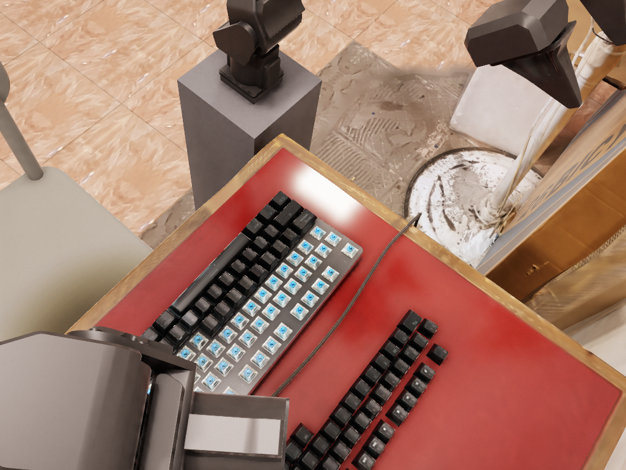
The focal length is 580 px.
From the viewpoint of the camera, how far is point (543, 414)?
2.033ft

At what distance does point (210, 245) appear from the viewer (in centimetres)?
66.7

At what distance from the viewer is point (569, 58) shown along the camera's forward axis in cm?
41.6

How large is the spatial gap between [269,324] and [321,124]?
1.263 meters

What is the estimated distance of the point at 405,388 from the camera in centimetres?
61.5

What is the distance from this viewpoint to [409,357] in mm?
620

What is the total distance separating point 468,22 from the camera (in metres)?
2.080

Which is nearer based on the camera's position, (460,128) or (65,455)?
(65,455)

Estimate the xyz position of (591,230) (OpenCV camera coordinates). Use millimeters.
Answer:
(461, -8, 953)

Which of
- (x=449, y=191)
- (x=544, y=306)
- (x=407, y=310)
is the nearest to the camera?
(x=407, y=310)

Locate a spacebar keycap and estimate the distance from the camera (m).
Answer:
(220, 263), 0.627 m

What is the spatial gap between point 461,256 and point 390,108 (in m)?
0.555

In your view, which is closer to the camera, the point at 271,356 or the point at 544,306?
the point at 271,356

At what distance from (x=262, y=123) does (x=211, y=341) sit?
0.305 metres

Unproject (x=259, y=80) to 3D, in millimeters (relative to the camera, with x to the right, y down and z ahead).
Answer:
(-69, -200, 745)

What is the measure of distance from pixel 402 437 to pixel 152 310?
0.296 m

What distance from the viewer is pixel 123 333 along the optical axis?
0.305 m

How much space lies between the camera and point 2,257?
95.3 cm
